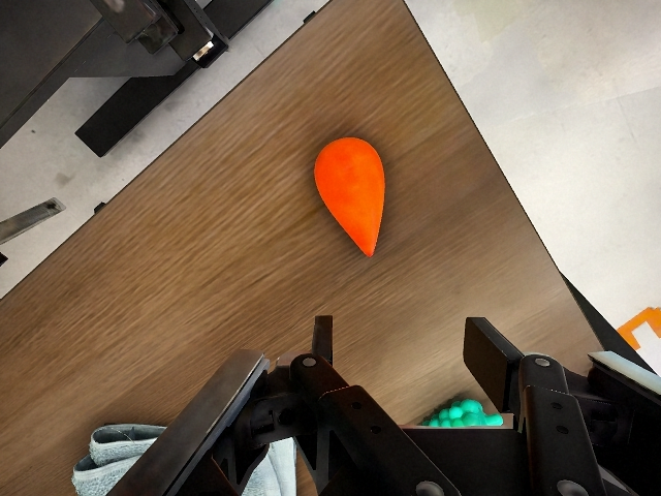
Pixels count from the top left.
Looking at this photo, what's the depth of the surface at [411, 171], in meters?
about 0.238 meters
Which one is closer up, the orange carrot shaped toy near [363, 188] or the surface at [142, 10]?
the surface at [142, 10]
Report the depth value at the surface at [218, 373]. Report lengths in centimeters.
about 10.4 centimeters
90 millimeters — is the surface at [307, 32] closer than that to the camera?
no
